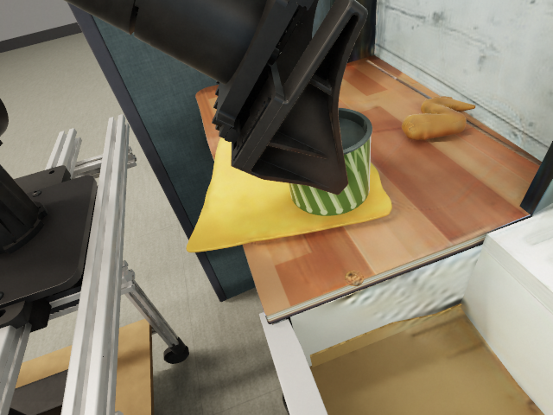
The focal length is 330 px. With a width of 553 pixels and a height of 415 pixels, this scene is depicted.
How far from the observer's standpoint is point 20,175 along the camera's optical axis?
152.3 cm

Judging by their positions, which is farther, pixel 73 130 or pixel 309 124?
pixel 73 130

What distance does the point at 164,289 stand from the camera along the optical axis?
0.919 m

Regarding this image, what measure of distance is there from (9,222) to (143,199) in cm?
101.2

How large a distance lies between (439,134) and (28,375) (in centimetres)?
76.9

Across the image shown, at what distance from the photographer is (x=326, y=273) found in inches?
9.12

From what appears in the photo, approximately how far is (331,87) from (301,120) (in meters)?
0.028

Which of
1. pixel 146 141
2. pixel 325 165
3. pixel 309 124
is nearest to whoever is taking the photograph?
pixel 309 124

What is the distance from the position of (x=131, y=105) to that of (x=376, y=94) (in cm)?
34.9

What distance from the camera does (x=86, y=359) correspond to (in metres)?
0.206

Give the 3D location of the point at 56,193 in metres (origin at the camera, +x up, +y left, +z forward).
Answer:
(0.014, 0.213, 0.324)

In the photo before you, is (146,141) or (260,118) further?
(146,141)

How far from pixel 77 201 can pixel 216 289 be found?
554 millimetres

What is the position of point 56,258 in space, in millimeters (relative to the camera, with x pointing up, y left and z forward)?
(-39, 169, 257)

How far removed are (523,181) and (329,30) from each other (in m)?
0.216

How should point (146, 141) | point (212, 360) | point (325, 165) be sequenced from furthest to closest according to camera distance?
1. point (212, 360)
2. point (146, 141)
3. point (325, 165)

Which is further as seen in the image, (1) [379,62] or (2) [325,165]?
(1) [379,62]

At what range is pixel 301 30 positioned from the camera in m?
0.230

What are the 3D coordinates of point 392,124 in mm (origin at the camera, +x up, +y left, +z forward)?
(89, -124, 355)

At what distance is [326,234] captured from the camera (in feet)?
0.845

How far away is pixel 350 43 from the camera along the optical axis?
0.150 meters

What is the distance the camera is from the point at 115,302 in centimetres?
24.3

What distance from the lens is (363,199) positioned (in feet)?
0.849
